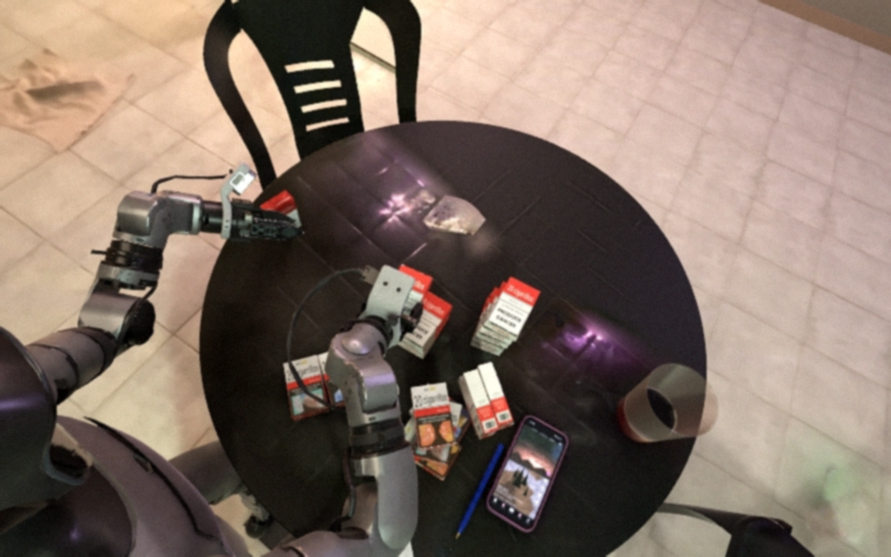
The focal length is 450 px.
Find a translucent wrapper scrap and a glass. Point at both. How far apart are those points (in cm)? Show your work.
Translucent wrapper scrap: at (453, 212), depth ≈ 93.9 cm
Glass: at (685, 410), depth ≈ 71.7 cm
Difference in the image plane ≈ 49.9 cm
Depth difference = 93.9 − 71.7 = 22.2 cm
Total distance = √(difference in the image plane² + depth difference²) = √(49.9² + 22.2²) = 54.6 cm
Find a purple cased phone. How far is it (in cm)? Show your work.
Position in the image: (527, 470)
Opposite edges: (506, 521), (549, 425)
Size in the image = √((549 − 506)² + (521 − 425)²) = 105 px
Physical size ≈ 15.9 cm
Depth = focal length × physical size / size in the image = 450 × 15.9 / 105 = 68.1 cm
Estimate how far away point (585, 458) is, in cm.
73.7
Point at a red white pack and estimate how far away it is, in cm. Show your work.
Position in the image: (477, 403)
Opposite edges: (467, 372), (489, 436)
Size in the image = √((489 − 467)² + (436 − 372)²) = 68 px
Physical size ≈ 9.6 cm
Depth = focal length × physical size / size in the image = 450 × 9.6 / 68 = 63.5 cm
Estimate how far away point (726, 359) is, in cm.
169.8
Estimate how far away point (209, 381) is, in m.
0.75
